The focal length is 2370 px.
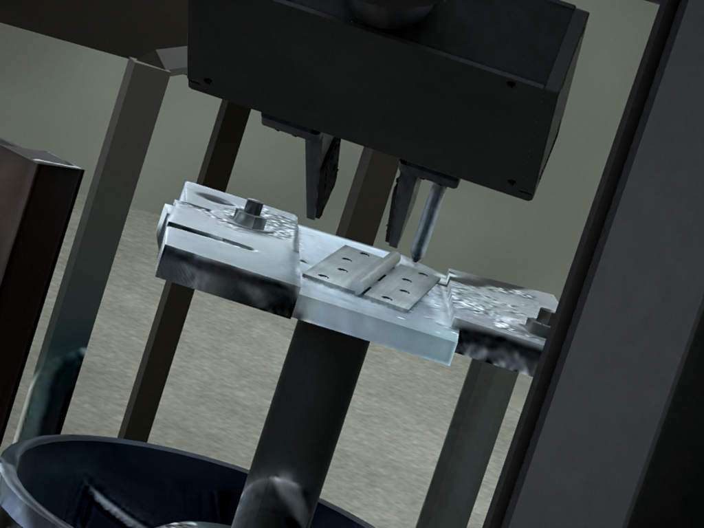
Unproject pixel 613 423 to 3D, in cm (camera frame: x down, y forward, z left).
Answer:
(3.0, 44.9, -5.0)

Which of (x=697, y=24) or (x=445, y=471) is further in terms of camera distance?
(x=445, y=471)

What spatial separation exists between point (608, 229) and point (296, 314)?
2.237 feet

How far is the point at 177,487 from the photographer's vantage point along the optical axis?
166.6 centimetres

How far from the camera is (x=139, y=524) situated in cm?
166.4

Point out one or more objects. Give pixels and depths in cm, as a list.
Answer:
- grey metal hinge (405,289): 122.9 cm

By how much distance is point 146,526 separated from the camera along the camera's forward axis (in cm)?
166.6

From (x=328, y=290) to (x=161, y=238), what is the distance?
0.306ft

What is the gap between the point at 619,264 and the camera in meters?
0.46

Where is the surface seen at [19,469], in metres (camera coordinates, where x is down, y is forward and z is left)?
(0.134, 1.549, 0.218)

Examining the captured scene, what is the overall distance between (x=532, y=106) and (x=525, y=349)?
10.41 inches

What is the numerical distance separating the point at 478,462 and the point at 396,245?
263mm

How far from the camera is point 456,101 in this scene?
95.6 centimetres

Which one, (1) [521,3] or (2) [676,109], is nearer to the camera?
(2) [676,109]

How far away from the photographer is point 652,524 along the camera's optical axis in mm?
444

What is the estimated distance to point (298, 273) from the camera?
116.5 centimetres

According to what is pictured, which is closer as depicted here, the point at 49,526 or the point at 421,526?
the point at 421,526

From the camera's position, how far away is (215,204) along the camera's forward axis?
50.74 inches
